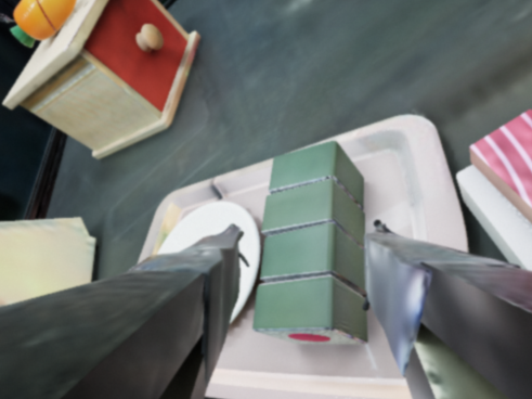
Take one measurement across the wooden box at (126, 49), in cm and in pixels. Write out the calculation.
Physical size ≈ 18.6 cm
Edge pixels: (71, 137), (158, 1)
Size in pixels = √((158 - 71)² + (137 - 1)²) = 161 px
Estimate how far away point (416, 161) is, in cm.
16.1
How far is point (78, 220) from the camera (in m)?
0.33
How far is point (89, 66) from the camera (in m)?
0.30
